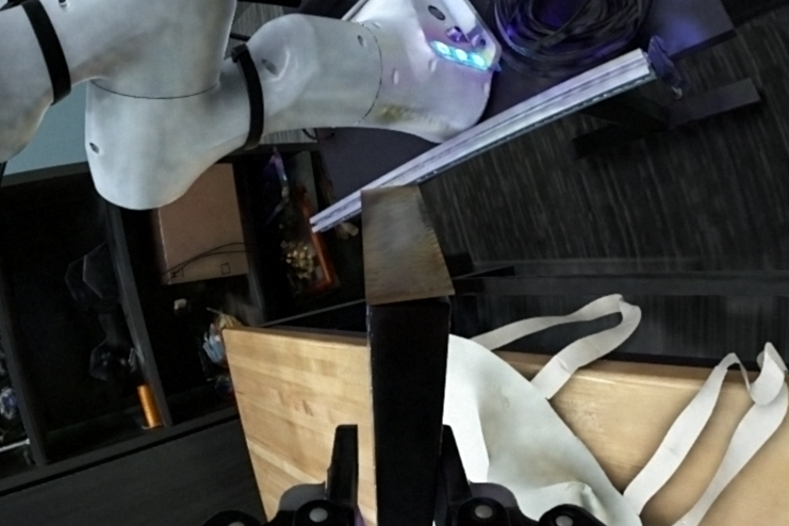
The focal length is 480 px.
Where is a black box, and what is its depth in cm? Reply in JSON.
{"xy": [418, 325], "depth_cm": 11.0}
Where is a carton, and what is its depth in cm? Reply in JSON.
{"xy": [191, 222], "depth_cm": 128.6}
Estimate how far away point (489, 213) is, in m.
1.646
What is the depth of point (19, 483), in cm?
99.5
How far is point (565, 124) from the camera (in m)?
1.315
